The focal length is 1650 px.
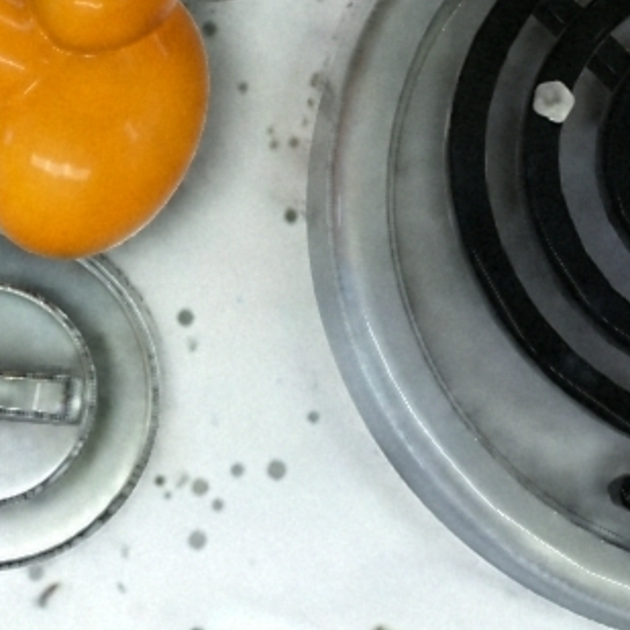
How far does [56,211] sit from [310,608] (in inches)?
2.87

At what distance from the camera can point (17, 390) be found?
233 mm

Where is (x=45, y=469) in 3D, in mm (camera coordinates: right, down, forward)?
(-40, 23, 242)

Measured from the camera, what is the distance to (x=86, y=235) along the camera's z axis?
0.238m

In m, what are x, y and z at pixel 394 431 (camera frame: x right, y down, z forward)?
(0.012, 0.017, 0.250)

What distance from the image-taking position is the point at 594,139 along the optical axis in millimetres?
259

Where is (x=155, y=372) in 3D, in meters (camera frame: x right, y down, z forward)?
(-0.024, 0.009, 0.252)

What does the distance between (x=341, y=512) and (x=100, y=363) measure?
4.4 centimetres

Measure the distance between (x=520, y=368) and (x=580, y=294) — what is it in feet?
0.056

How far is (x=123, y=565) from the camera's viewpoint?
25.4 cm

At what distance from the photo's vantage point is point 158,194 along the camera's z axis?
0.791ft

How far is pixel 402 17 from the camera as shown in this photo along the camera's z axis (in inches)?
9.94

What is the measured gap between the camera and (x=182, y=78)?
9.47 inches

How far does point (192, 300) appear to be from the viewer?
258 millimetres

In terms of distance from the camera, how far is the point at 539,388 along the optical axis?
255mm
